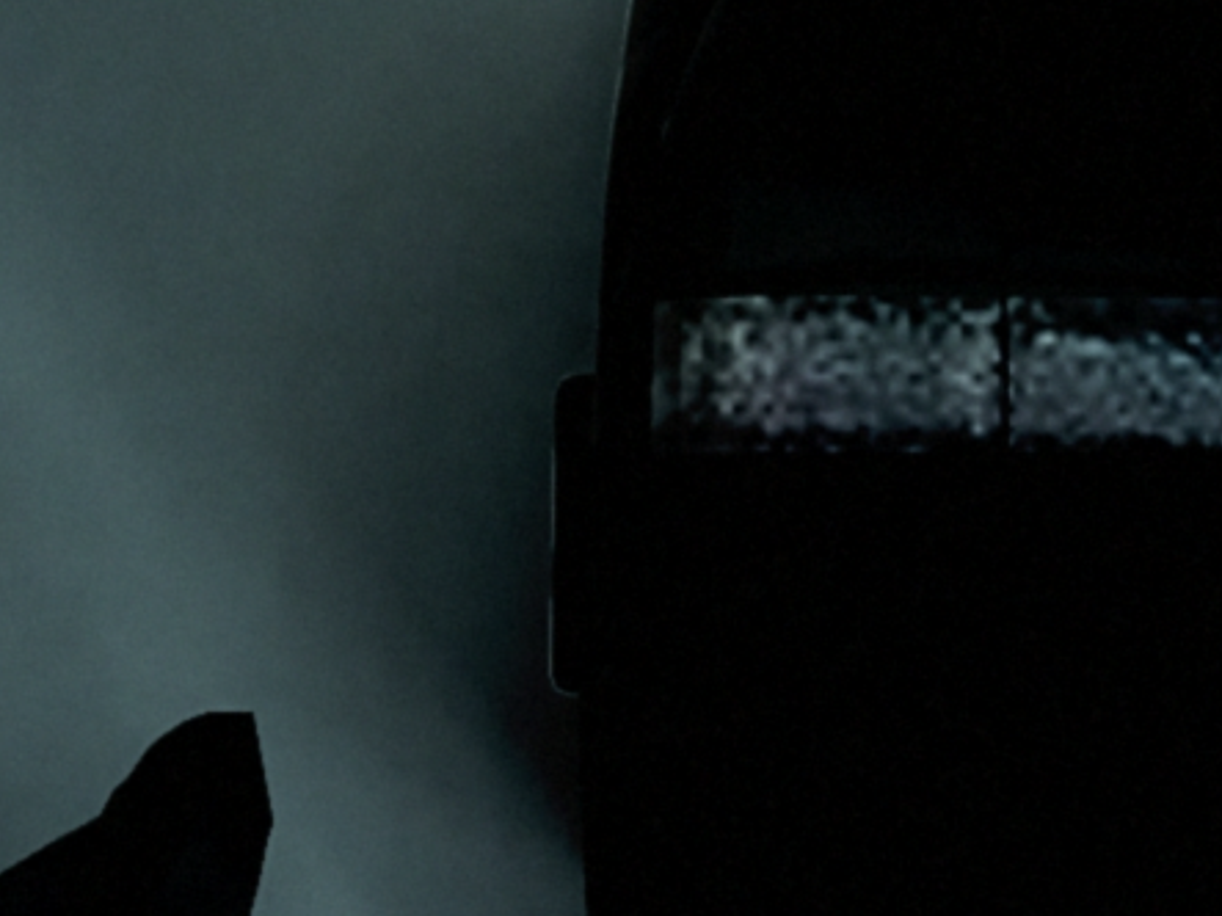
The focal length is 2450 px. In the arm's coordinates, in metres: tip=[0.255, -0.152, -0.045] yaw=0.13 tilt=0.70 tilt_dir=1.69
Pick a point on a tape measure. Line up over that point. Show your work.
Tape measure: pixel (936, 131)
Spot straight below the gripper: (940, 788)
Gap right in the picture ≈ -0.003 m
Gap up in the picture ≈ 0.040 m
Picture right, in the arm's axes = (cos(yaw), sin(yaw)) = (cos(0.13), sin(0.13)) = (0.992, 0.130)
Picture up, in the arm's axes = (-sin(yaw), cos(yaw)) = (-0.130, 0.992)
Move = gap right × picture right + gap up × picture up = -0.003 × (0.992, 0.130) + 0.040 × (-0.130, 0.992) = (-0.008, 0.039) m
Target = tip + move = (0.255, -0.152) + (-0.008, 0.039) = (0.247, -0.113) m
Distance to move = √((-0.008)² + 0.039²) = 0.040 m
Already lined up (within 0.02 m)? 0.040 ≥ 0.02, so no
